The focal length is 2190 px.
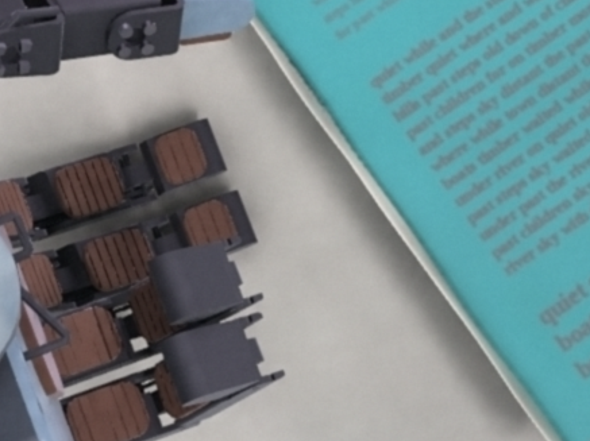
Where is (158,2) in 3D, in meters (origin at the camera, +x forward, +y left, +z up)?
(0.626, 0.039, 0.063)

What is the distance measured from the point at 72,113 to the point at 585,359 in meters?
0.201

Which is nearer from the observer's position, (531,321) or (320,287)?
(531,321)

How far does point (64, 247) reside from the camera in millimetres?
734

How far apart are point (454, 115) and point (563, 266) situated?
0.060 metres

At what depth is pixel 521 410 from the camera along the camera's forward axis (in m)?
0.764

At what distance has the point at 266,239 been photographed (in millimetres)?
769

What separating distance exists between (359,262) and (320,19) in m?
0.096

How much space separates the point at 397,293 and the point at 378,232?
0.022 m

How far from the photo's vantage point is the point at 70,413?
0.676 meters

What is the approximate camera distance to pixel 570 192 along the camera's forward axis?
2.344 ft

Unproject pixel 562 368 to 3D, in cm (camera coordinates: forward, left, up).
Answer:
(70.8, -8.6, -4.8)

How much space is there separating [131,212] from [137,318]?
3.76 inches

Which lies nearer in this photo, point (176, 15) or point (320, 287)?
point (176, 15)

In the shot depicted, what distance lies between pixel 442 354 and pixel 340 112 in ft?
0.337

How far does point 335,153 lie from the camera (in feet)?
2.537

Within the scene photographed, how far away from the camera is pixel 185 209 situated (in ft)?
2.465

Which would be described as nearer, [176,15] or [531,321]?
[176,15]

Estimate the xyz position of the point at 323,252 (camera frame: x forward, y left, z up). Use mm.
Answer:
(769, -10, -11)

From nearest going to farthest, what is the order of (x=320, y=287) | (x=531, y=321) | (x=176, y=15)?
(x=176, y=15)
(x=531, y=321)
(x=320, y=287)

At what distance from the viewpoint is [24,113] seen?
772 mm

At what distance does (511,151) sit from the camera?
0.716 meters

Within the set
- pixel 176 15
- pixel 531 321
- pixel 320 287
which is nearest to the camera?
pixel 176 15
